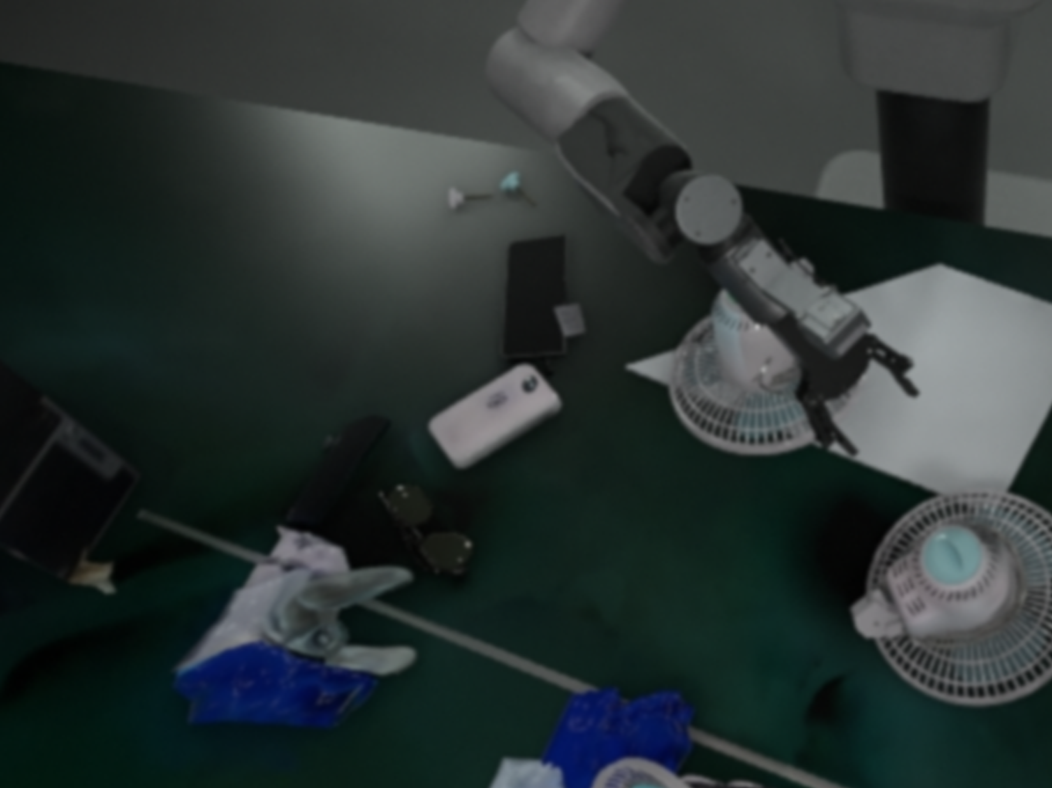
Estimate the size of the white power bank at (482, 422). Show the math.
Physical span ~ 13.4 cm
Opposite edges: (442, 447), (546, 383)
Apparent span = sqrt((546 - 442)**2 + (447 - 383)**2) = 122 px
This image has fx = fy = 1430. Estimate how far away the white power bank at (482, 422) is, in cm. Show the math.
Distance from the camera = focal length * physical span / apparent span = 1430 * 13.4 / 122 = 157.1 cm
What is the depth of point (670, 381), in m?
1.556
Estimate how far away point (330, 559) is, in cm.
155.5
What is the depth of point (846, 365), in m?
1.284
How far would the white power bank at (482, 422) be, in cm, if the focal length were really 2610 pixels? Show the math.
Distance from the camera = focal length * physical span / apparent span = 2610 * 13.4 / 122 = 286.7 cm
